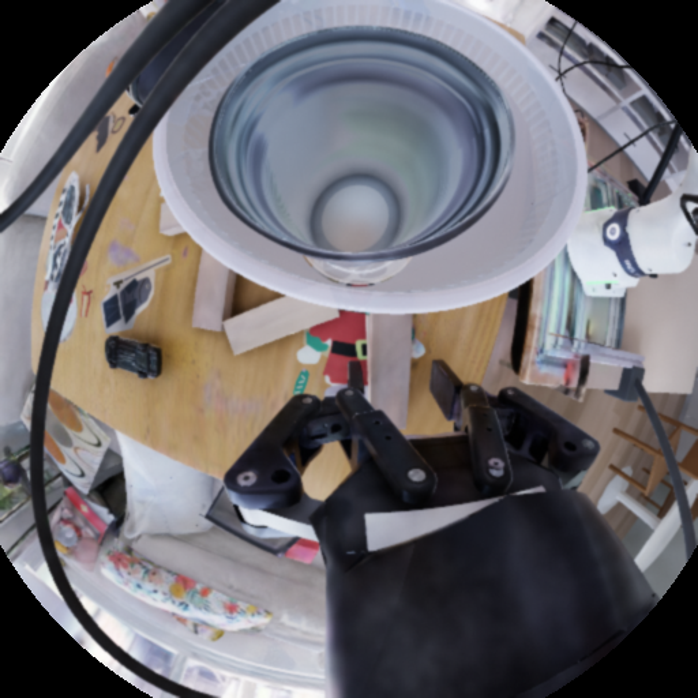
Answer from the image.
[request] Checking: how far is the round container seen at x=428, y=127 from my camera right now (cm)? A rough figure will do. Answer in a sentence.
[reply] The distance from the camera to the round container seen at x=428, y=127 is 10 cm.
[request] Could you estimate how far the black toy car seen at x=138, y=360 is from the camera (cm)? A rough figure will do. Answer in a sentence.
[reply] The distance from the camera to the black toy car seen at x=138, y=360 is 17 cm.
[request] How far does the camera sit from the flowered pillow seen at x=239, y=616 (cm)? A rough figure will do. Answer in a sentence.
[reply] The image puts the flowered pillow seen at x=239, y=616 at a depth of 62 cm.
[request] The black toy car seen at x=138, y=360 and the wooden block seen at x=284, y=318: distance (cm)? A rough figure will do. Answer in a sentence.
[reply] The direct distance between the black toy car seen at x=138, y=360 and the wooden block seen at x=284, y=318 works out to 12 cm.
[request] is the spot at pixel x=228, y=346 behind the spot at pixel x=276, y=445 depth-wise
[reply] yes
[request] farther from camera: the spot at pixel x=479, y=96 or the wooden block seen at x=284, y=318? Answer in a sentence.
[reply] From the camera's viewpoint, the farther of the spot at pixel x=479, y=96 and the wooden block seen at x=284, y=318 is the wooden block seen at x=284, y=318.
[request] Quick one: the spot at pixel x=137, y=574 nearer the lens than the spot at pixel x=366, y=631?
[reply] no
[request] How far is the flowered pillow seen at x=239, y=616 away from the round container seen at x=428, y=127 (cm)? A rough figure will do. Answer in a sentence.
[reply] The flowered pillow seen at x=239, y=616 and the round container seen at x=428, y=127 are 130 cm apart.
